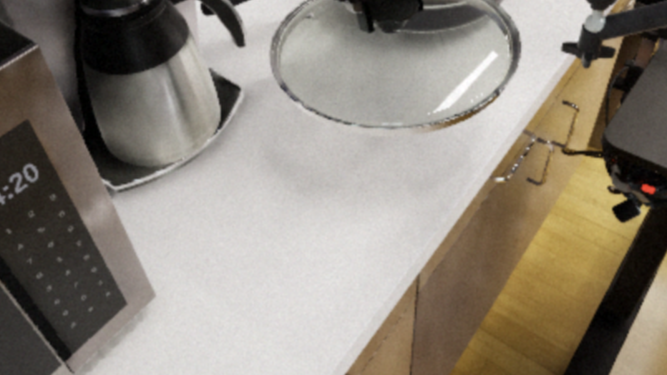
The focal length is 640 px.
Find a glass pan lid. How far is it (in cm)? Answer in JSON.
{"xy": [425, 88], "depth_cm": 63.4}
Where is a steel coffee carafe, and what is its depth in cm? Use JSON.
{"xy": [163, 85], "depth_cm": 67.6}
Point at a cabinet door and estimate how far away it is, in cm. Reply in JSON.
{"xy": [390, 367], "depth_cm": 86.1}
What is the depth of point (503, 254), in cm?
123.3
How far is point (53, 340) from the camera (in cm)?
51.7
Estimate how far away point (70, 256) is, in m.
0.491
